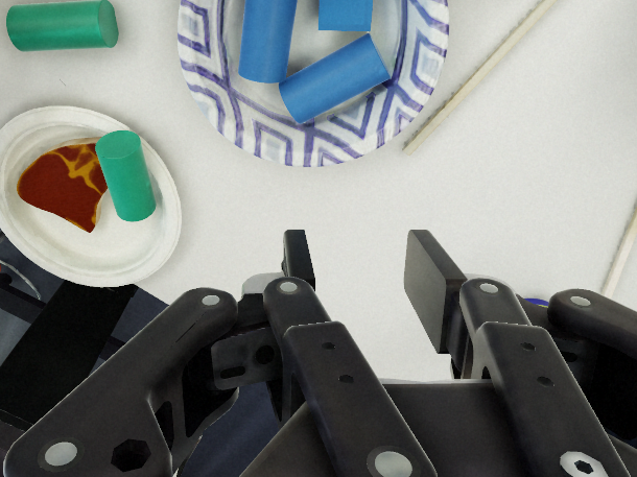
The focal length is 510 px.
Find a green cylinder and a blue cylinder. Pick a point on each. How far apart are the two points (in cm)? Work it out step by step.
Green cylinder: pixel (42, 32), depth: about 31.1 cm
Blue cylinder: pixel (270, 24), depth: about 28.4 cm
Gap in the image plane: about 13.8 cm
Depth gap = 31.1 - 28.4 = 2.7 cm
Total distance = sqrt(gap in the image plane^2 + depth gap^2) = sqrt(13.8^2 + 2.7^2) = 14.1 cm
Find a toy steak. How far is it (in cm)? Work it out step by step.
Location: (77, 173)
Opposite edges: (37, 157), (106, 190)
Apparent span = sqrt((106 - 37)^2 + (190 - 157)^2) = 76 px
True span: about 5.3 cm
Depth = focal length * true span / apparent span = 510 * 5.3 / 76 = 35.6 cm
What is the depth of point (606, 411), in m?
0.11
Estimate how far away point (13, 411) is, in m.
0.40
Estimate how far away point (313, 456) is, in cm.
7.8
